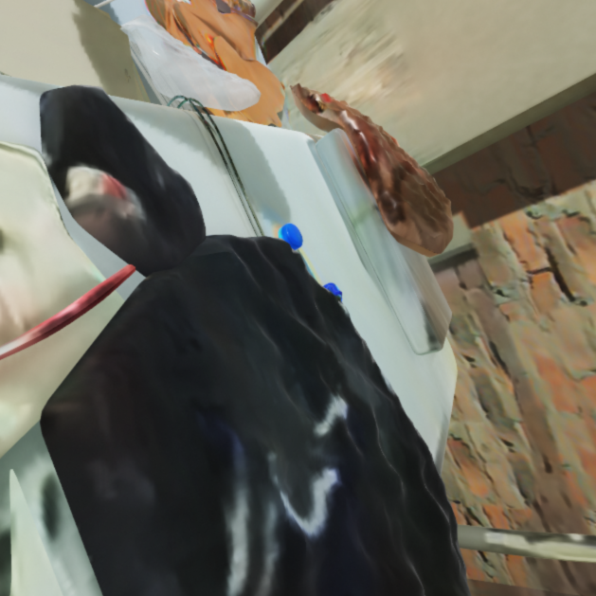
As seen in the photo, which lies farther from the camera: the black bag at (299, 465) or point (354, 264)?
point (354, 264)
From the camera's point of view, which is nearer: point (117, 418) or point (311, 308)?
point (117, 418)
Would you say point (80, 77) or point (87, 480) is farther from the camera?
point (80, 77)
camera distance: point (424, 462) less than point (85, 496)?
no
